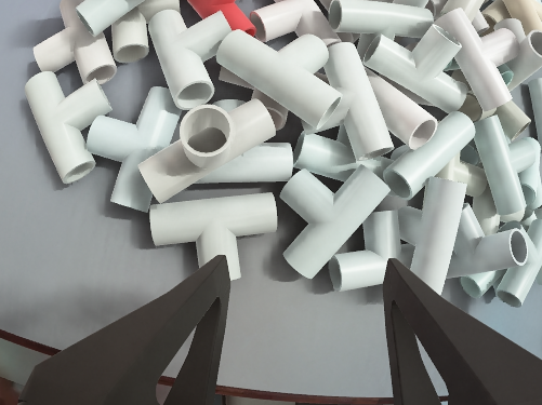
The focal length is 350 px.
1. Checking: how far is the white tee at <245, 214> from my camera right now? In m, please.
approximately 0.193 meters
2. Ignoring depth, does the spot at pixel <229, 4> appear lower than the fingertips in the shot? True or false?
false
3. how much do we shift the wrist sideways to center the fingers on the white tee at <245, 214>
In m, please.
left 0.037 meters
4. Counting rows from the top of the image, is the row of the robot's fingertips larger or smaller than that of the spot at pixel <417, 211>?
larger
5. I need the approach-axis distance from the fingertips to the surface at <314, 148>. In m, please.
approximately 0.106 meters
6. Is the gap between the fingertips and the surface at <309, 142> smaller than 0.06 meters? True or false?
false
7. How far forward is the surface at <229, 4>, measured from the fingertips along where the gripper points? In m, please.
approximately 0.151 meters
